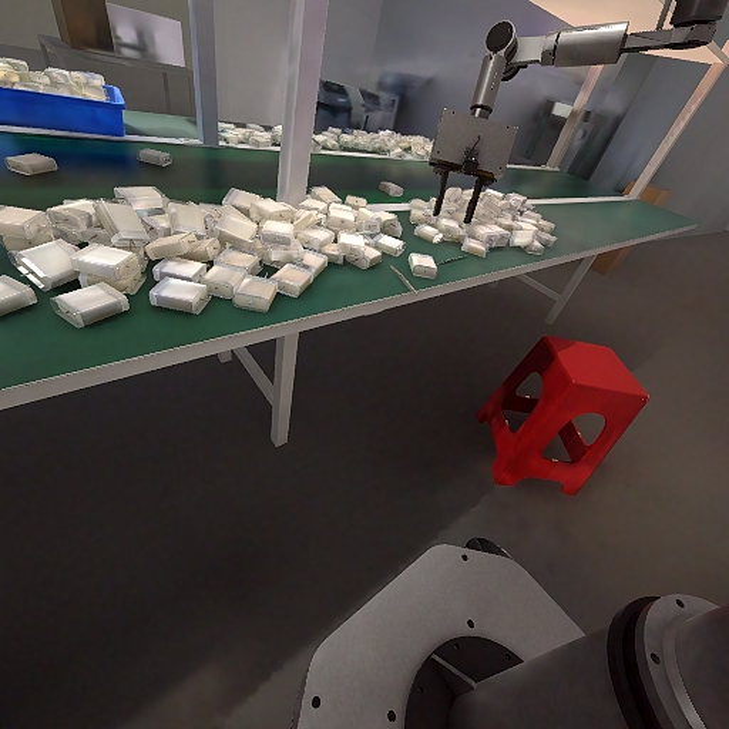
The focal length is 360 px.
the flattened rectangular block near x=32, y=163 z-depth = 0.578 metres.
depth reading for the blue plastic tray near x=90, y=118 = 0.773 metres.
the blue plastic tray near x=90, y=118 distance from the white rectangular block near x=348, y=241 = 0.695 metres.
